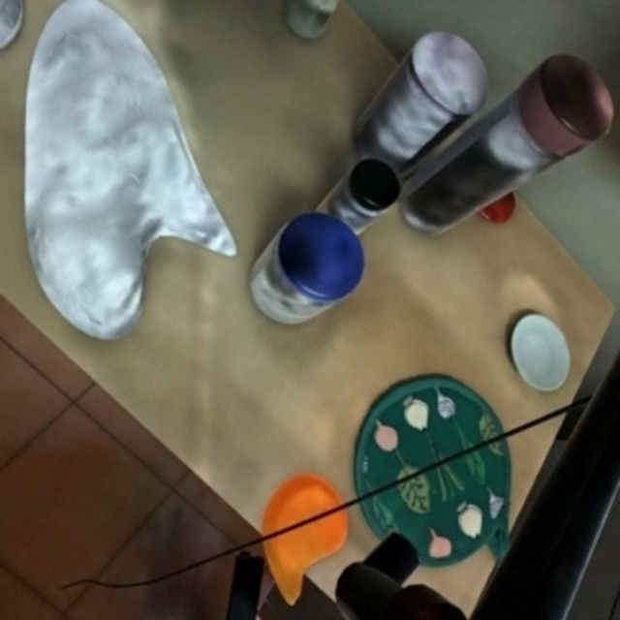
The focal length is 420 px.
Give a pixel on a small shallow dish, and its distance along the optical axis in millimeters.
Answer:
(549, 354), 538 millimeters

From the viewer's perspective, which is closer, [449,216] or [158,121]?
[158,121]

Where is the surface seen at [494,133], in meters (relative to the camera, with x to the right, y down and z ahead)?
(0.161, -0.154, 0.368)

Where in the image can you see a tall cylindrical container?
[484, 157]

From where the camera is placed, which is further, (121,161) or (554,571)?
(121,161)

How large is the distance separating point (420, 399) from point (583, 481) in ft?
0.91

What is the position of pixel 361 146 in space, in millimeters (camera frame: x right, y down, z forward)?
(60, -187, 485)

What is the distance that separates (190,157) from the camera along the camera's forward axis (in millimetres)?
420

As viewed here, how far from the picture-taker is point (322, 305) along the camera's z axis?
13.83 inches

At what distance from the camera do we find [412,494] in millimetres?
421

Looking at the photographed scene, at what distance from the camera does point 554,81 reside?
0.32m

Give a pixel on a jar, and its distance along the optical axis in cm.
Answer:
(449, 92), 38.8 cm

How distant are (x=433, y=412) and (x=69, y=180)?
41.8cm

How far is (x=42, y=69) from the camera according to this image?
0.39m

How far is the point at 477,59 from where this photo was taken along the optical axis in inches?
16.21

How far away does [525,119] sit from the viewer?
33.9 centimetres

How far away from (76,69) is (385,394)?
43.3 cm

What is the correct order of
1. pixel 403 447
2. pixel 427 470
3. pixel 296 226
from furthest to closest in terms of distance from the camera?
pixel 403 447, pixel 296 226, pixel 427 470

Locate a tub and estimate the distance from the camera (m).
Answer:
(297, 282), 0.329 m

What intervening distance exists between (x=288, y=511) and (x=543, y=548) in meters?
0.26

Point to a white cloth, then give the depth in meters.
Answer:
(115, 183), 0.384 meters

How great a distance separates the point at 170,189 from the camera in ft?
1.30
